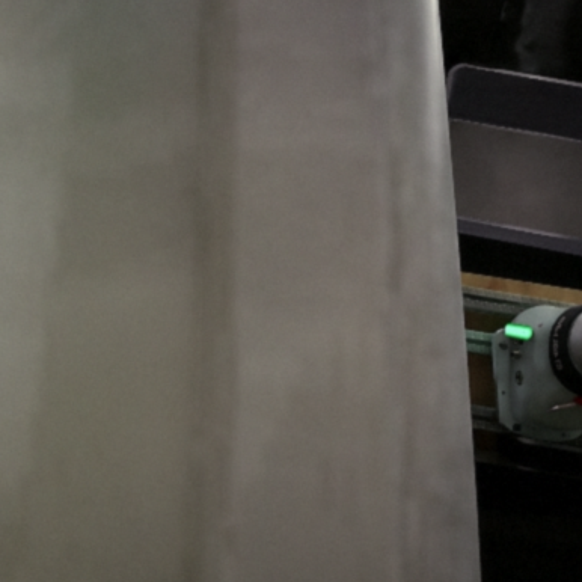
The storage box at <567, 147> — depth? I need it in centimeters. Spell it out.
Ninety-six centimetres.
How far off is the spot at pixel <525, 70> from the spot at pixel <314, 548>? I need it in centimeters. Spell it out.
One hundred fifteen centimetres.
Is the spot at pixel <217, 254> more remote from the camera than the spot at pixel <504, 168>?
No.
Can you estimate how far the storage box at <567, 147> is from the spot at pixel <217, 254>? I need it in centimeters. Spell it out.
One hundred twenty-four centimetres.
